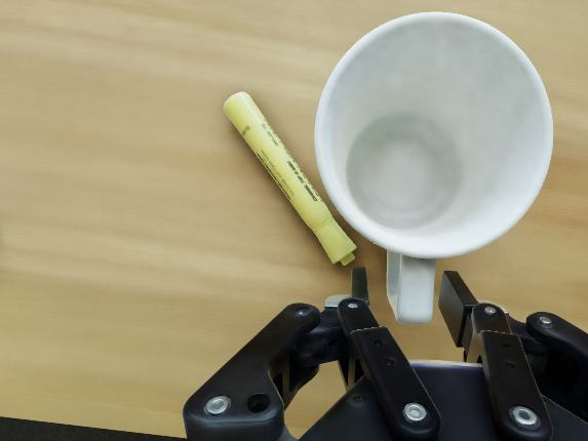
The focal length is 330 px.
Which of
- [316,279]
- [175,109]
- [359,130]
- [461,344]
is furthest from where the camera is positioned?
[175,109]

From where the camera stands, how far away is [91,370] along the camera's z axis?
0.246 meters

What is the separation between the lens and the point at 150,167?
24.5 centimetres

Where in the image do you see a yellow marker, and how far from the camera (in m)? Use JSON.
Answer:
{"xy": [310, 208], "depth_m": 0.208}

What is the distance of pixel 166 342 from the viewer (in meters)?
0.239

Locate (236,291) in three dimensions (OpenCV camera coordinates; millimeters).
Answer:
(-34, 51, 232)

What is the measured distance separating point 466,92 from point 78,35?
24.0cm

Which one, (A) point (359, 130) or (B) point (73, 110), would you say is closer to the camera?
(A) point (359, 130)

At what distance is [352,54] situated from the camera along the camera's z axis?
0.136m

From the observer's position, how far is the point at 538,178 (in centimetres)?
12.1

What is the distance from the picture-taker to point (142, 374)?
0.788 feet

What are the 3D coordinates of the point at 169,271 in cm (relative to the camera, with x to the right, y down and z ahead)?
(-7.8, 3.7, 24.0)

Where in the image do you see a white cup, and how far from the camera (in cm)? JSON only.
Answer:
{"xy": [404, 166], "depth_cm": 21.2}

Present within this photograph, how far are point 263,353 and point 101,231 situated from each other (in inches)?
7.48

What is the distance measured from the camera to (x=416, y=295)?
0.447ft

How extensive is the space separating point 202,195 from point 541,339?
20.7 cm

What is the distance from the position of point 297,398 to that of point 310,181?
150 millimetres

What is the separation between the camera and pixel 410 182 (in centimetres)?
21.1
